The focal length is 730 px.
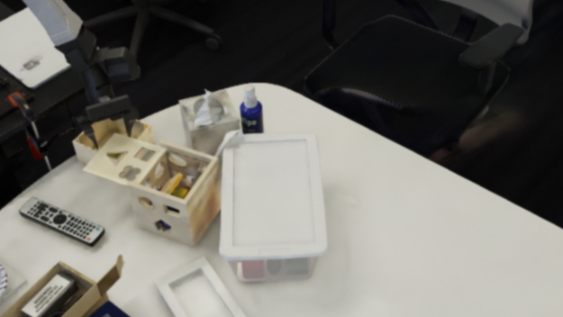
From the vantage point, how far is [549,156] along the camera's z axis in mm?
2741

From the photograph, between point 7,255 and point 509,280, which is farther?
point 7,255

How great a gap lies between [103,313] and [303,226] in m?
0.413

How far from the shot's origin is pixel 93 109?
5.038 ft

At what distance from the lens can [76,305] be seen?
4.065 feet

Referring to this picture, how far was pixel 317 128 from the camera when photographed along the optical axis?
1.791m

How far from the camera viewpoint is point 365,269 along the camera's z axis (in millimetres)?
1486

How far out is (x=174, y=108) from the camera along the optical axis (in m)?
1.864

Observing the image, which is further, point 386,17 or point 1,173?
point 386,17

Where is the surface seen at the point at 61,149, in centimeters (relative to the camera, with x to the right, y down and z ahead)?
(-85.7, -3.7, 286.7)

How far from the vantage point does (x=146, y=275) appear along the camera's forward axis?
4.911 ft

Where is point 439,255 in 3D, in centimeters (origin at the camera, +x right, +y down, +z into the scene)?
(32.5, 20.0, 150.4)

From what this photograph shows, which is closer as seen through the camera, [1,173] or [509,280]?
[509,280]

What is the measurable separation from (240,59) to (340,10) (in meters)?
0.586

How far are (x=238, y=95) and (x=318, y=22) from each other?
161.8cm

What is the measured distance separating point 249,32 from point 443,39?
1295mm

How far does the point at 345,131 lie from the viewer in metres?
1.781

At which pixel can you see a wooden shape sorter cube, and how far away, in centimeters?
(187, 224), 148.9 centimeters
